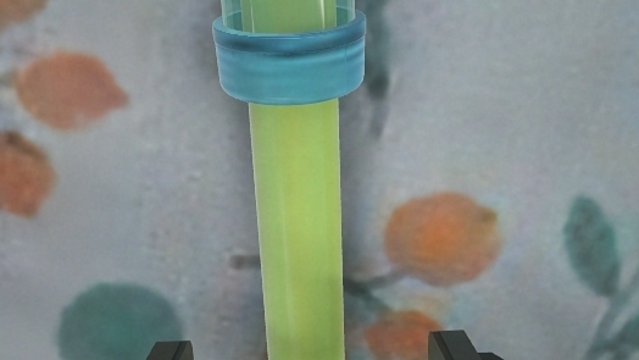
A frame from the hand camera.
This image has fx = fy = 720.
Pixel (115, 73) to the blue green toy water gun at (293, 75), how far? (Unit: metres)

0.053

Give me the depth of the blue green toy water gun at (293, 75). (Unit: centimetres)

13.2

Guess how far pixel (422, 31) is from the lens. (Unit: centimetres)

16.2

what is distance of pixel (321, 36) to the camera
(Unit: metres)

0.130

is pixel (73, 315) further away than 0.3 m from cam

No.

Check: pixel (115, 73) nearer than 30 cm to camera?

Yes.

